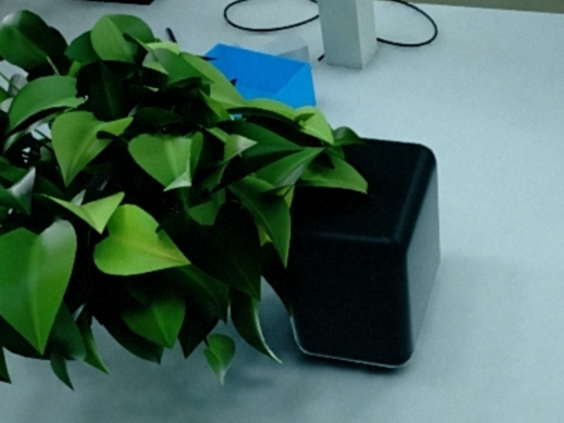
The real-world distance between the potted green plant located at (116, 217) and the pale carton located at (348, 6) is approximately 23.7 inches.
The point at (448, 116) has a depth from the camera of 41.4 inches.
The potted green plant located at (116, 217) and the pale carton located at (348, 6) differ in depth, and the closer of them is the potted green plant.
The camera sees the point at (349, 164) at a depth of 28.8 inches.
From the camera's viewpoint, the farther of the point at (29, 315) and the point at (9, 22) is the point at (9, 22).
